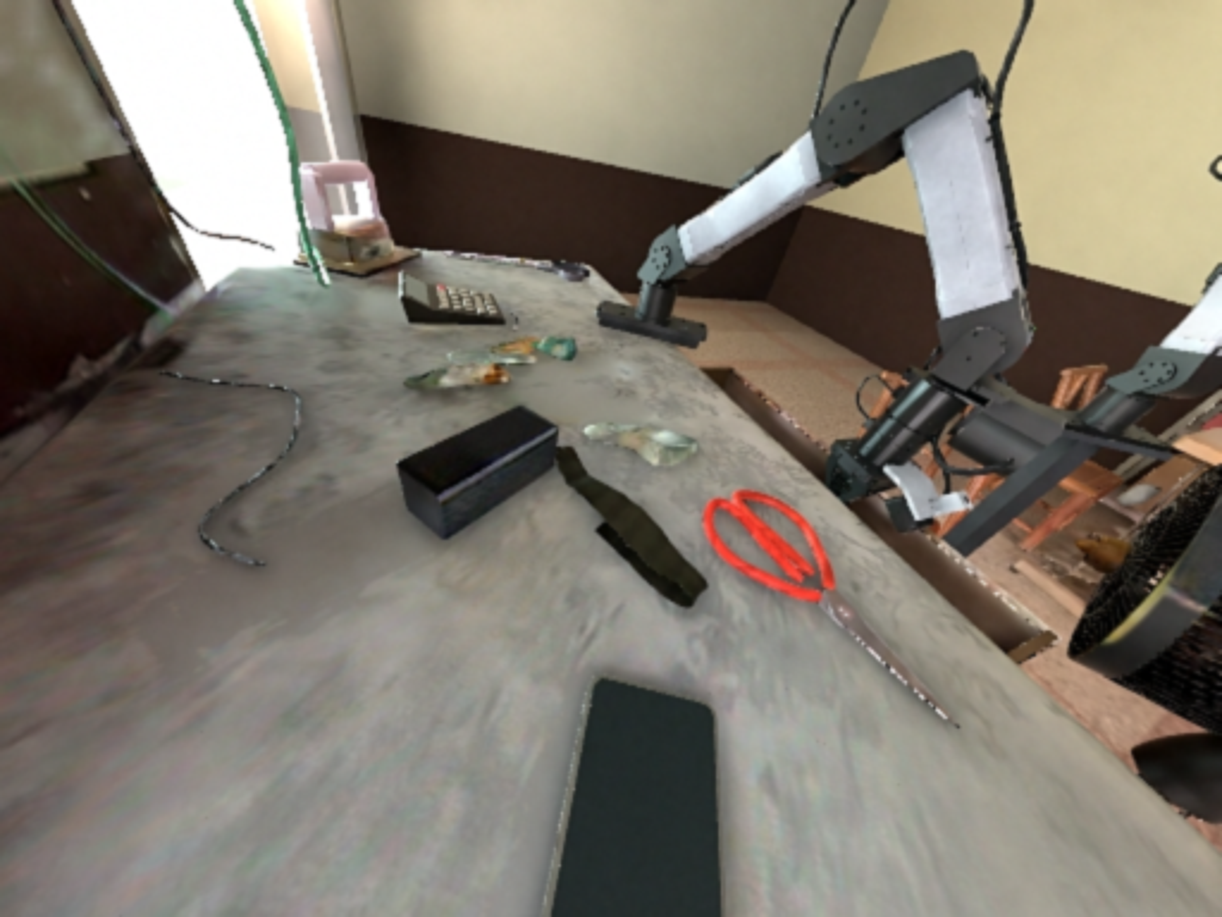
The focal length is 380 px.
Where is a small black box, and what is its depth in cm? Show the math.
Pixel: (523, 450)
Edge pixels: (406, 508), (558, 432)
Span in the image = sqrt((558 - 406)**2 + (508 - 432)**2) = 170 px
True span ~ 13.3 cm
Distance = focal length * true span / span in the image = 380 * 13.3 / 170 = 29.7 cm
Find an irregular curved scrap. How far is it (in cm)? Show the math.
Pixel: (621, 435)
Edge pixels: (597, 440), (694, 452)
Span in the image = sqrt((694 - 597)**2 + (452 - 440)**2) = 98 px
True span ~ 10.7 cm
Distance = focal length * true span / span in the image = 380 * 10.7 / 98 = 41.5 cm
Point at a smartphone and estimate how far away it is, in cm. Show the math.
Pixel: (631, 758)
Edge pixels: (566, 795), (720, 795)
Span in the image = 720 - 566 = 154 px
True span ~ 7.6 cm
Distance = focal length * true span / span in the image = 380 * 7.6 / 154 = 18.8 cm
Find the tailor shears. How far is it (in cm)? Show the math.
Pixel: (559, 266)
Edge pixels: (444, 250), (589, 275)
Span in the image = sqrt((589 - 444)**2 + (275 - 250)**2) = 147 px
True span ~ 31.9 cm
Distance = focal length * true span / span in the image = 380 * 31.9 / 147 = 82.5 cm
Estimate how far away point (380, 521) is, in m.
0.29
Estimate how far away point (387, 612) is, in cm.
24.1
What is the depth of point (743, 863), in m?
0.18
